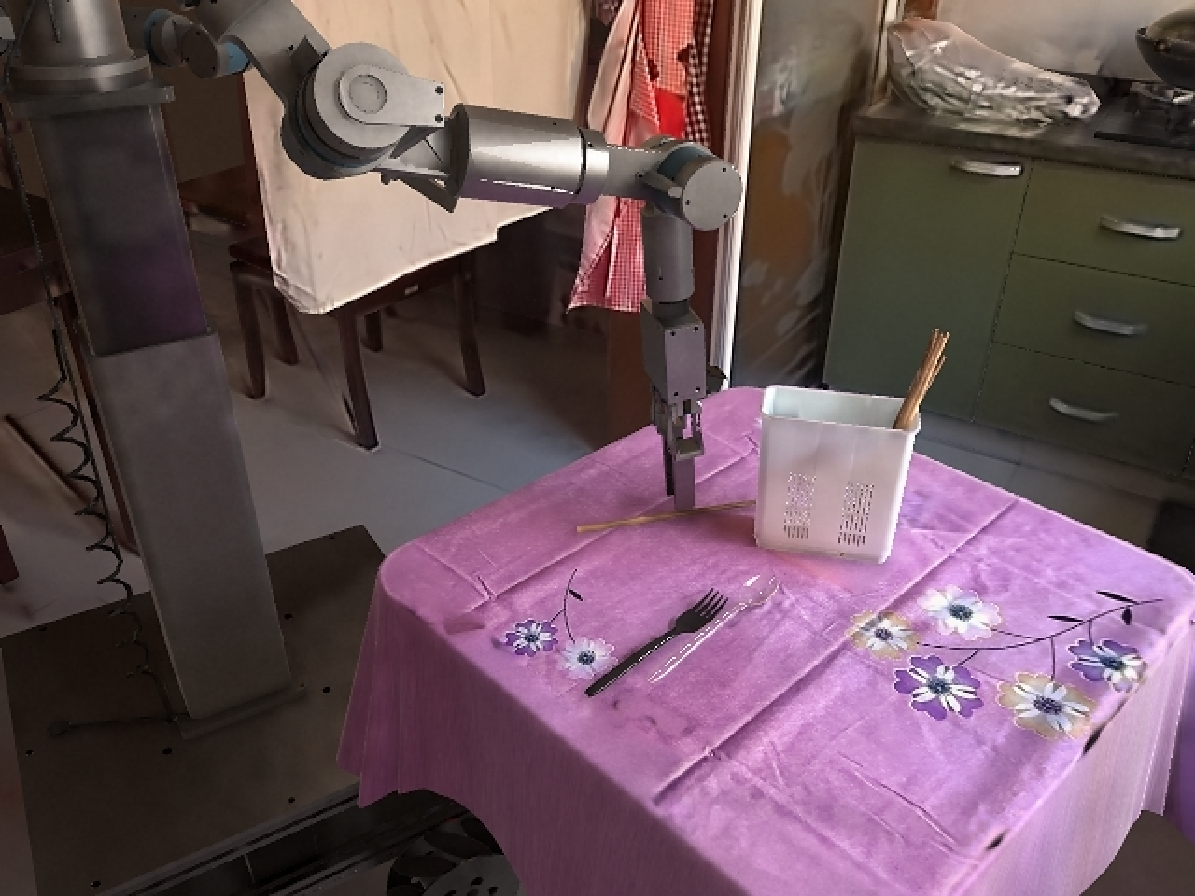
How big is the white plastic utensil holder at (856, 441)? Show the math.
Actual size ~ 17.1 cm
Edge pixels: (825, 555), (842, 392)
Apparent size = sqrt((842 - 825)**2 + (555 - 392)**2) = 164 px
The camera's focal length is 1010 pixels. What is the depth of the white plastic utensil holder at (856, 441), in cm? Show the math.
Depth = focal length * actual size / apparent size = 1010 * 17.1 / 164 = 105.3 cm
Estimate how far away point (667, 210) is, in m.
0.869
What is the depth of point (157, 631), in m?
1.552
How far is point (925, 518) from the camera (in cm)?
110.3
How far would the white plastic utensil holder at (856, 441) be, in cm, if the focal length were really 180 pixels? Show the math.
Depth = focal length * actual size / apparent size = 180 * 17.1 / 164 = 18.8 cm
